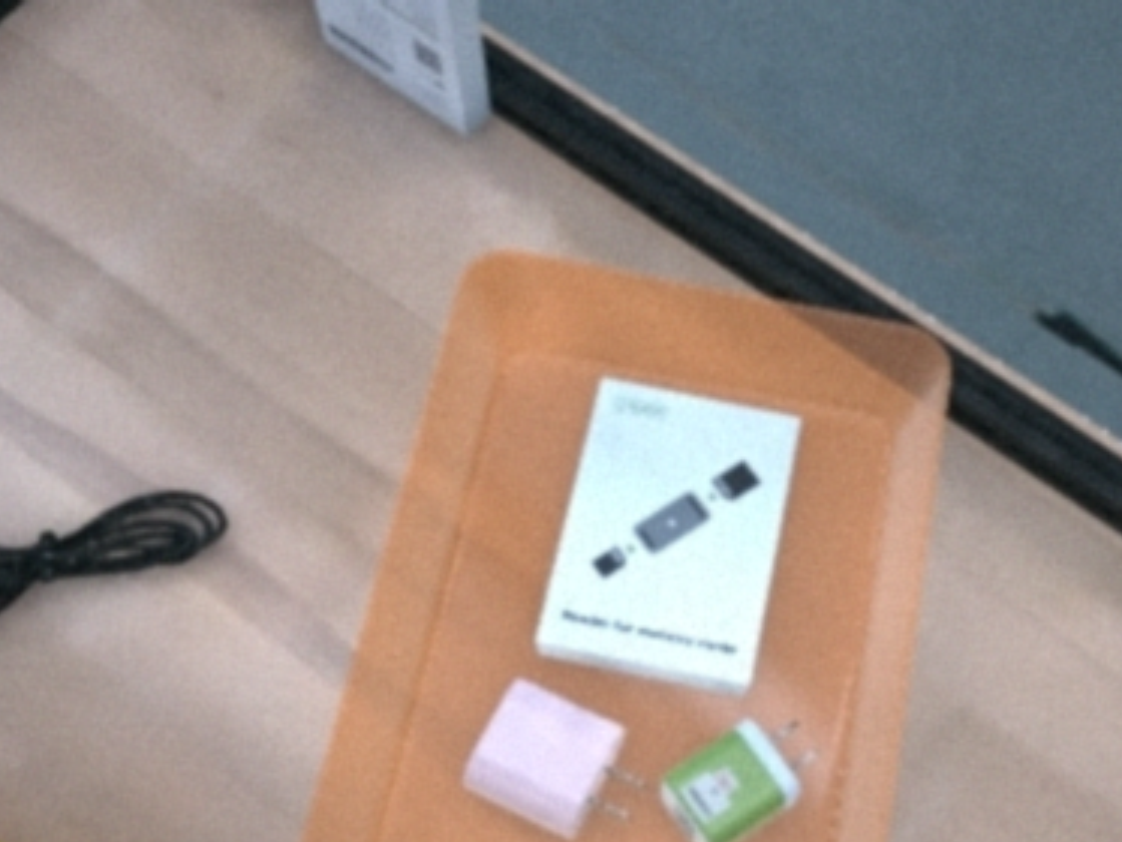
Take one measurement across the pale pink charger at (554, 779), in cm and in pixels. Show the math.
Physical size ≈ 4.2 cm
Opposite edges: (534, 820), (588, 712)
Size in pixels = √((588 - 534)² + (820 - 712)²) = 121 px
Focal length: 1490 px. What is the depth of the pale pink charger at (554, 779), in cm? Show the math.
Depth = focal length · physical size / size in pixels = 1490 · 4.2 / 121 = 51.7 cm
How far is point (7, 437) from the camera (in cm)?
58.6
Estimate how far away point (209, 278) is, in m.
0.62
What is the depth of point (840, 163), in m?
1.63
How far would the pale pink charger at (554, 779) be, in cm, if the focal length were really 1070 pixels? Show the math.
Depth = focal length · physical size / size in pixels = 1070 · 4.2 / 121 = 37.1 cm
